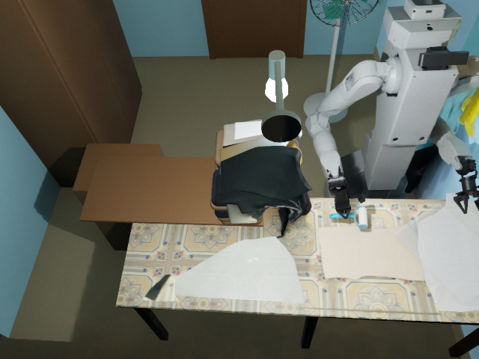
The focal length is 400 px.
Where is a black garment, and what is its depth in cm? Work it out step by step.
Location: (283, 180)
Edge pixels: (220, 170), (303, 174)
Size in the image = √((303 − 220)² + (174 − 170)²) = 83 px
True size ≈ 36.6 cm
Depth = focal length × true size ÷ size in the image = 400 × 36.6 ÷ 83 = 176.4 cm
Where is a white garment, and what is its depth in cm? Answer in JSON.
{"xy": [251, 126], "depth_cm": 189.3}
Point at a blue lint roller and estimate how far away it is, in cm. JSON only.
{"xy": [361, 211], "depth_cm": 189.6}
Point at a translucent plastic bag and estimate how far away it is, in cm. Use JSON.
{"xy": [262, 280], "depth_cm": 176.3}
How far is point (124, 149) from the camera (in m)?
2.345
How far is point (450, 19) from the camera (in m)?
1.600
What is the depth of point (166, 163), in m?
2.242
